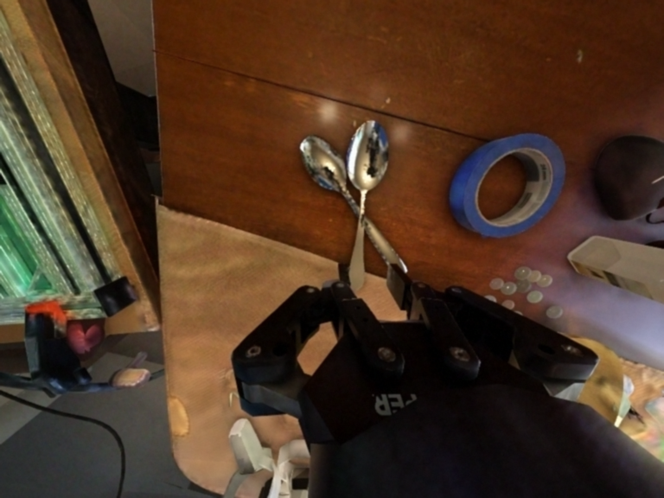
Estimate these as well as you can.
Checking the silver spoon @ 334,175 against pixel 291,296, the one with less depth is pixel 291,296.
The straight-line distance between the spice jar @ 596,256 and the blue masking tape @ 543,155 is 15.7 cm.
The blue masking tape @ 543,155 is at a depth of 20.1 cm.
